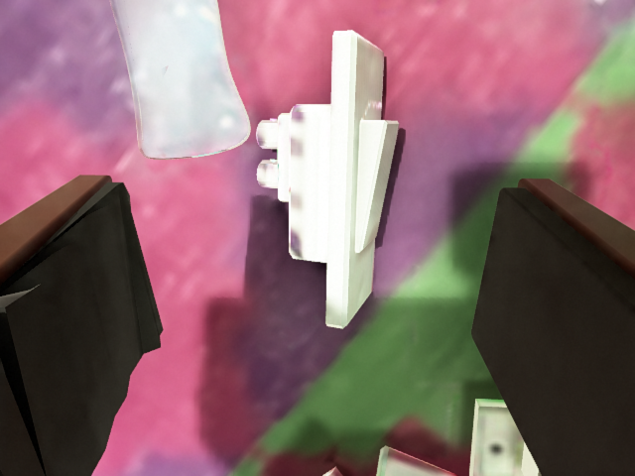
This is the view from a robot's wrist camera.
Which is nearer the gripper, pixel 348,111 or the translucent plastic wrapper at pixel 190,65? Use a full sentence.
In the comparison of the translucent plastic wrapper at pixel 190,65 and pixel 348,111, the gripper's nearest is pixel 348,111.
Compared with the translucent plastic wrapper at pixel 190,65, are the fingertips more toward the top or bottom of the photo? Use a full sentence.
The fingertips are nearer the bottom of the photo than the translucent plastic wrapper at pixel 190,65.
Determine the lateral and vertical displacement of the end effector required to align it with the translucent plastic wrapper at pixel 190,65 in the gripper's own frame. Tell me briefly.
You'd move 2.5 cm left and 2.3 cm up.
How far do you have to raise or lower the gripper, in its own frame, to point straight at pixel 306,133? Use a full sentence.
The TCP, moving up or down in the tool frame to center on pixel 306,133, needs to go 1.2 cm up.
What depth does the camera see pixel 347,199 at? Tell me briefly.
Pixel 347,199 sits 8.7 cm from the camera.
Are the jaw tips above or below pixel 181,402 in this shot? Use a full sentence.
The jaw tips appear above pixel 181,402 in the shot.
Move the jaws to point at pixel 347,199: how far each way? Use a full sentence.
In the plane at right angles to the fingers, the tool must move to align with pixel 347,199 by 0.6 cm right and 0.2 cm up.
